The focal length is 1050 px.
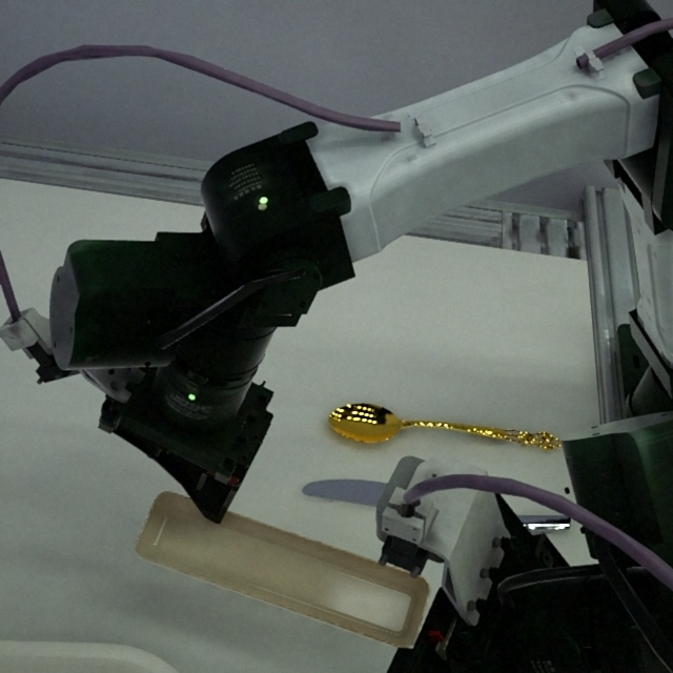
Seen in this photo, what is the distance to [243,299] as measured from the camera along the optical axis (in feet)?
1.814

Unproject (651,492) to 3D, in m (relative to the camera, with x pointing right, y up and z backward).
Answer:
(0.137, -0.068, -0.455)

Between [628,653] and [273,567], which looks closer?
[628,653]

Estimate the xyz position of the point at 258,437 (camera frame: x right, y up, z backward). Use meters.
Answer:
(-0.051, -0.066, -0.675)

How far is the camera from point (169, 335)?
1.815 feet

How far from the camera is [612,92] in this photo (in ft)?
1.772

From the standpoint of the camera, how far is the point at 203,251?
58.1 centimetres

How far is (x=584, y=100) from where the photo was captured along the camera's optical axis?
21.34 inches

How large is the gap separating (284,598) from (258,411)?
136 millimetres

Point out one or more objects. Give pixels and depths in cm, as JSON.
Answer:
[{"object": "silver knife", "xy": [341, 490], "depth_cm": 87.6}, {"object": "beige utensil tray", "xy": [220, 553], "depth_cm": 73.2}, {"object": "gold utensil", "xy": [360, 428], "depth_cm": 91.7}]

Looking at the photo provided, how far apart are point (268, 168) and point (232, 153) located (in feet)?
0.082

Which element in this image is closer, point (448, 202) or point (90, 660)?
point (448, 202)

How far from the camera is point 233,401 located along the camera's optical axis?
639 millimetres

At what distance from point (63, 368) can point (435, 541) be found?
0.222 metres

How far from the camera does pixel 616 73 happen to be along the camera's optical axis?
1.786 feet

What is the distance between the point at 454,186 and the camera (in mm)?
557

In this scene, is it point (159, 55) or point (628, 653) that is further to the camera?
point (159, 55)

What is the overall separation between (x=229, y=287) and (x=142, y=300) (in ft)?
0.157
